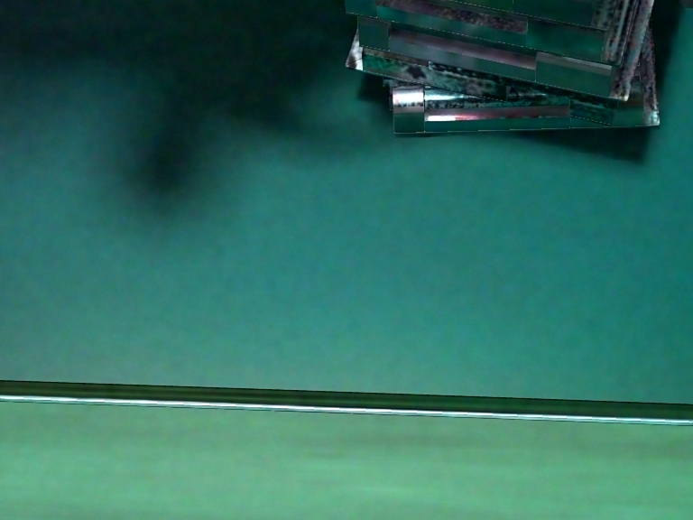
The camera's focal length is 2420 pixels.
| distance from camera to the spot at (417,61) (cm) | 75.3 |
| the spot at (112,122) ↔ the spot at (351,91) distance (cm) | 7.8 |
| distance from camera to the spot at (96,162) (cm) | 77.5 |
| the spot at (351,91) depth estimate (cm) | 78.3 |
| depth reading for the spot at (112,122) (cm) | 78.2 |
| measured distance the spot at (96,162) to the spot at (229,226) (cm) | 5.0 |
| sensor-to-spot at (229,226) distance (cm) | 76.2 |
| the spot at (327,133) depth (from camera) (cm) | 77.6 |
